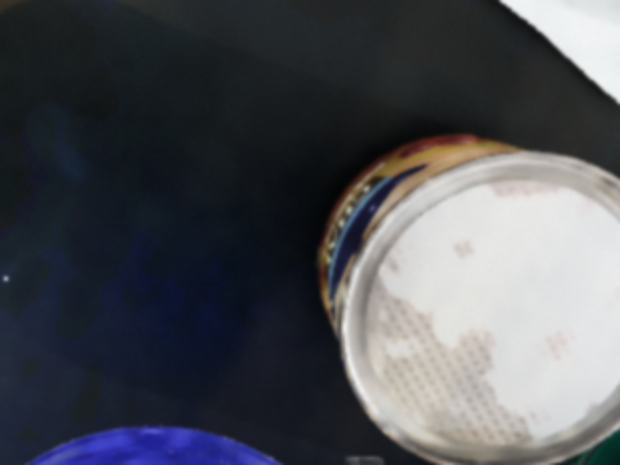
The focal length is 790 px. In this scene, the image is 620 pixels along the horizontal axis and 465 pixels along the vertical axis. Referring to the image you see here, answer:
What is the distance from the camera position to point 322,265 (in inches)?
9.91

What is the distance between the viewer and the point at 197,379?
0.880 feet

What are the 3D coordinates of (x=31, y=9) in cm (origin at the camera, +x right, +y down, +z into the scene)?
(-8.6, -6.8, 23.8)

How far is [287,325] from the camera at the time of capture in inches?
10.53

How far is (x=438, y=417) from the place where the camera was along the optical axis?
8.45 inches

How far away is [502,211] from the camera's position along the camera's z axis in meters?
0.205

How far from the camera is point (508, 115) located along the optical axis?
0.855 ft

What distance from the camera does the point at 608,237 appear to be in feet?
0.685

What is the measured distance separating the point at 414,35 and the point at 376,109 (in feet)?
0.080

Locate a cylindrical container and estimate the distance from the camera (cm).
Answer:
(350, 271), 20.1 cm

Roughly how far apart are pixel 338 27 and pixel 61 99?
8.8cm

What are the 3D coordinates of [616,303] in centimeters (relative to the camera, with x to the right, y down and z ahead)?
(7.7, 1.9, 21.3)

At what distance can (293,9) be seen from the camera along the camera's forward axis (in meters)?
0.247
